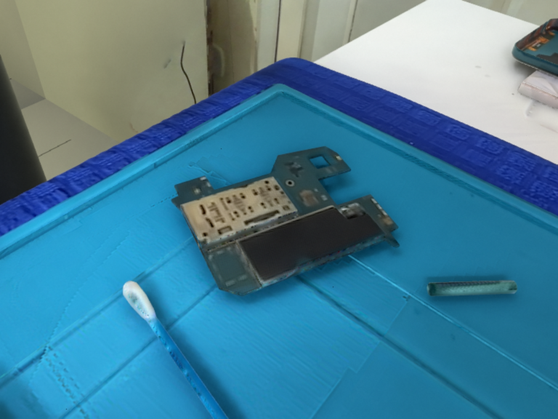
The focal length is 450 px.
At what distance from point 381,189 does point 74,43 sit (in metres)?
1.338

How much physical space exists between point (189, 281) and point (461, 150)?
0.431 ft

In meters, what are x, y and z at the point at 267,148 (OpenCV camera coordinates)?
(-0.005, -0.025, 0.187)

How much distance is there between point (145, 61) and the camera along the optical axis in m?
1.128

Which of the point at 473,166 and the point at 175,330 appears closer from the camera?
the point at 175,330

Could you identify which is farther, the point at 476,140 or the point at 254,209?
the point at 476,140

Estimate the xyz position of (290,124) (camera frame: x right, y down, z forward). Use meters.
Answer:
(0.005, -0.038, 0.201)

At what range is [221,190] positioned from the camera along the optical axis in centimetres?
15.3

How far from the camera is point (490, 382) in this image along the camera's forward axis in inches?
4.86

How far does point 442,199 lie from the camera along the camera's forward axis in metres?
0.174

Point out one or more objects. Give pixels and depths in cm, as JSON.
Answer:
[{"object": "circuit board", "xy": [296, 233], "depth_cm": 14.4}, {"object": "blue cotton swab", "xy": [149, 313], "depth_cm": 12.3}]

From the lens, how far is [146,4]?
101.4 cm

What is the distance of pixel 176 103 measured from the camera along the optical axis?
1148 millimetres

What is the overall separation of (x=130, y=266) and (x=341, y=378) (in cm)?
7.1

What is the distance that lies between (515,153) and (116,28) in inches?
44.77

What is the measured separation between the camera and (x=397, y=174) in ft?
0.598

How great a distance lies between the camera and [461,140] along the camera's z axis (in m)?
0.203

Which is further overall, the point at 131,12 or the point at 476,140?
the point at 131,12
